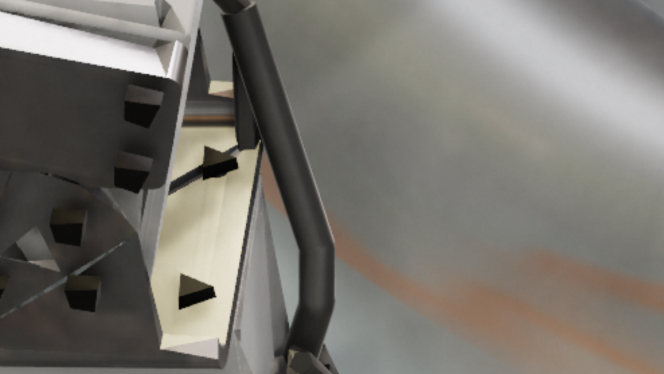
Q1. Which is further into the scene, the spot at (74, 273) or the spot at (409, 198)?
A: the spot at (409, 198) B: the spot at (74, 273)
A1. A

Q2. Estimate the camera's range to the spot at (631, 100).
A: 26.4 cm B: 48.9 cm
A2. B

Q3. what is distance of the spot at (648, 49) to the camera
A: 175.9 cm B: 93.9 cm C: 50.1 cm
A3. C

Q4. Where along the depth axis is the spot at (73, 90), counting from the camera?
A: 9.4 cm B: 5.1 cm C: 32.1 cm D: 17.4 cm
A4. C

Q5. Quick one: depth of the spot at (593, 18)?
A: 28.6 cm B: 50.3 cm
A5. B

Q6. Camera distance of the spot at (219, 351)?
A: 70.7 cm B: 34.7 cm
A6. B

